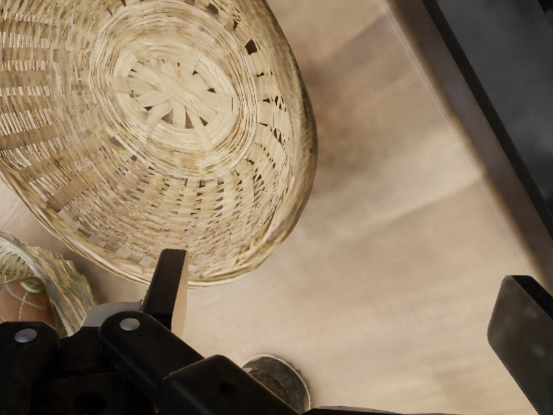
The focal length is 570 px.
Would you say the spot at pixel 72,12 is behind the spot at pixel 475,262, depth-wise, from the camera's view? Reply YES or NO. YES
In this photo, does the wicker basket at 157,26 lie less than 5 inches from the point the shot was taken from? Reply YES or NO. NO
Say how far the spot at pixel 475,262 is from the wicker basket at 157,26. Use a full sentence. Measured point to point, the spot at pixel 475,262 and the wicker basket at 157,26 are 7.7 inches apart.
